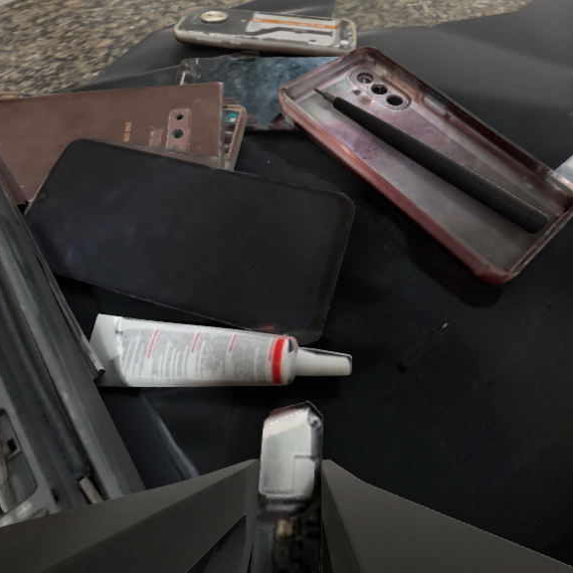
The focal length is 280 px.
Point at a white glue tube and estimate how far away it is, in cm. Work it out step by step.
Pixel: (136, 347)
Opposite edges: (190, 386), (195, 325)
Apparent size = sqrt((195 - 190)**2 + (386 - 325)**2) = 61 px
True size ~ 2.4 cm
Depth = focal length * true size / apparent size = 280 * 2.4 / 61 = 11.0 cm
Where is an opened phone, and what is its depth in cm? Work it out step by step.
Pixel: (267, 32)
Opposite edges: (176, 23), (356, 39)
Apparent size = sqrt((356 - 176)**2 + (39 - 23)**2) = 181 px
True size ~ 14.8 cm
Depth = focal length * true size / apparent size = 280 * 14.8 / 181 = 22.9 cm
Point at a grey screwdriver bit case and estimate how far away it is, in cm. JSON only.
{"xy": [56, 385], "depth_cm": 9.6}
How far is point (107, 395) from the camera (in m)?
0.12
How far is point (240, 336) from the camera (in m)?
0.11
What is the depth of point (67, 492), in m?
0.09
